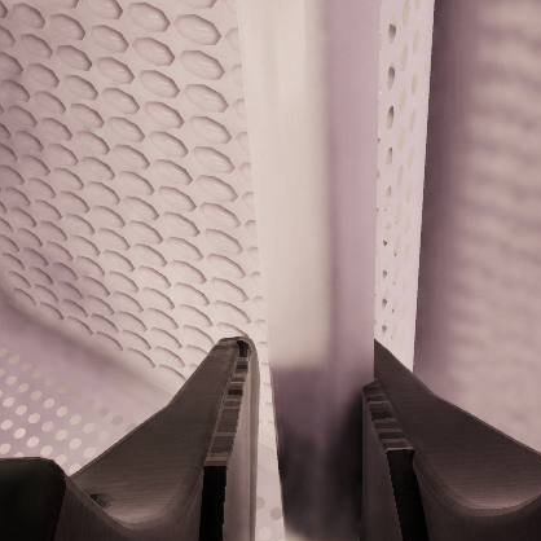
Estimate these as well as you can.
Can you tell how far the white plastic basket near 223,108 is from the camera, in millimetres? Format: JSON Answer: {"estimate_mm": 228}
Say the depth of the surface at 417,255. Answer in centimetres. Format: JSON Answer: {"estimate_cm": 20.0}
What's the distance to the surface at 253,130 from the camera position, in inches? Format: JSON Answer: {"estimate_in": 3.7}
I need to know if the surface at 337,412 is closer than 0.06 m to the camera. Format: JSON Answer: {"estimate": false}
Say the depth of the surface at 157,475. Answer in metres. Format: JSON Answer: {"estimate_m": 0.085}
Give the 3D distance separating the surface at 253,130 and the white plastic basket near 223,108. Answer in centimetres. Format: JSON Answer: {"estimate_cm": 13.6}
